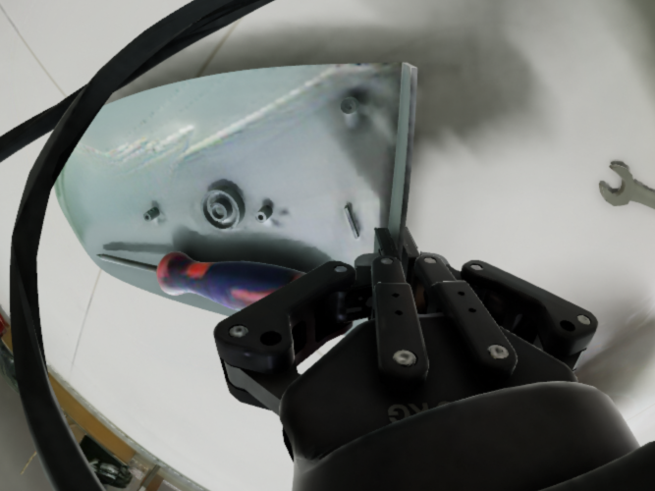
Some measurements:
How far off is the grey combination wrench at (626, 191) from whoever took this picture?
A) 6.3 inches
B) 10.4 inches
-> A
Give me the depth of pixel (545, 17).
A) 11.0 inches
B) 23.1 inches
C) 5.2 inches
-> C
distance camera pixel (600, 349)
A) 18.7 inches
B) 39.0 inches
C) 4.3 inches
D) 8.9 inches
-> D
How distant is the grey combination wrench at (626, 191) from pixel (600, 349)?
A) 6.4 inches
B) 13.6 inches
C) 3.0 inches
D) 28.9 inches
-> A
Along the viewing direction, how far away is pixel (449, 354)?
A) 1.4 inches
B) 3.2 inches
C) 2.1 inches
-> B
What's the distance from my viewpoint to pixel (22, 178)?
A) 17.4 inches
B) 12.4 inches
-> B
depth of pixel (455, 384)
A) 1.5 inches
B) 2.8 inches
-> B
